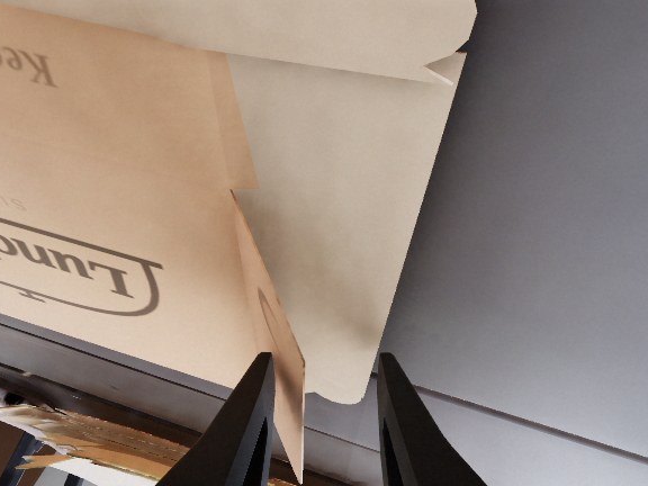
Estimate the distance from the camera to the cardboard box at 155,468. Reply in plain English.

The depth is 30.6 cm.

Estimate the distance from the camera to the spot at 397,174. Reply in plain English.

The depth is 7.2 cm.

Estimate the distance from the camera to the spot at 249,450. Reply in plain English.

The depth is 8.5 cm.

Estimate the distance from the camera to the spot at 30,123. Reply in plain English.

The depth is 9.6 cm.

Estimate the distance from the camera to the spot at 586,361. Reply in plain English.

The depth is 10.5 cm.

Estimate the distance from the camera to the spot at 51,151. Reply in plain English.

The depth is 10.1 cm.

